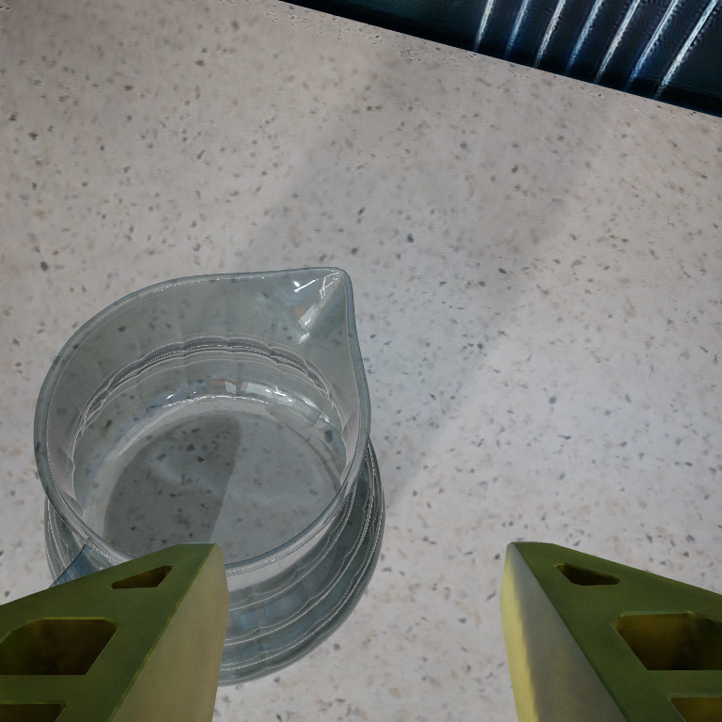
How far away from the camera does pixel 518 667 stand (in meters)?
0.086

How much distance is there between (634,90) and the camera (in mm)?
403

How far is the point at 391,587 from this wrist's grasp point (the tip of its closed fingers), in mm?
152

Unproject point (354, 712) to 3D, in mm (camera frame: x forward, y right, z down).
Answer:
(218, -2, 112)

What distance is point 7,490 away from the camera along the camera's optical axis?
0.773 feet

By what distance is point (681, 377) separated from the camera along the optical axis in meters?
0.297

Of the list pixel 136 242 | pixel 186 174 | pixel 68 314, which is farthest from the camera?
pixel 186 174

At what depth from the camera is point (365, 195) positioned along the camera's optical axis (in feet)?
1.054

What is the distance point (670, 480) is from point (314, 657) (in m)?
0.155

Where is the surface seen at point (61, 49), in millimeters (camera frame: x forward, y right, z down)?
(339, -149, -155)

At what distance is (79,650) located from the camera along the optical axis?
0.234ft

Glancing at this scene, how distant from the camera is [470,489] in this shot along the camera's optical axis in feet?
0.850

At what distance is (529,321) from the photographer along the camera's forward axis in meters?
0.300

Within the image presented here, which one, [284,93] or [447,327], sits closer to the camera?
[447,327]

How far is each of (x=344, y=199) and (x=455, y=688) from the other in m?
0.209

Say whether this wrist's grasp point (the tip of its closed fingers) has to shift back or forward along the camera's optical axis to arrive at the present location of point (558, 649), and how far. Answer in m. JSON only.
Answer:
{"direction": "back", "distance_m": 0.026}

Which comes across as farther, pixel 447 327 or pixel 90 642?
pixel 447 327

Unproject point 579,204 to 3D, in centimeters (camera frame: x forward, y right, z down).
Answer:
(33.7, 10.8, -7.7)

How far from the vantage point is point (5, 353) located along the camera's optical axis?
25.9 centimetres

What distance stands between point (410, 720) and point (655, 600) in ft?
0.571

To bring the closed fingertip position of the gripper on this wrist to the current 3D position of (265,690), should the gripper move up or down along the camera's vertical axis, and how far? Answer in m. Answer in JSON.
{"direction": "down", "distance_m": 0.075}

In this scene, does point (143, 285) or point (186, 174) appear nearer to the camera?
point (143, 285)

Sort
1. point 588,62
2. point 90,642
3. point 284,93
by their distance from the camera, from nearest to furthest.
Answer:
point 90,642, point 284,93, point 588,62

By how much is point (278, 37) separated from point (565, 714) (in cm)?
36.9

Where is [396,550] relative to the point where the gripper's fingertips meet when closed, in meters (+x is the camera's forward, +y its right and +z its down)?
(0.149, 0.013, 0.038)

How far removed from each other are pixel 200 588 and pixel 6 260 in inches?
9.61

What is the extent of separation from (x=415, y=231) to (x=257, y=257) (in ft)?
0.244
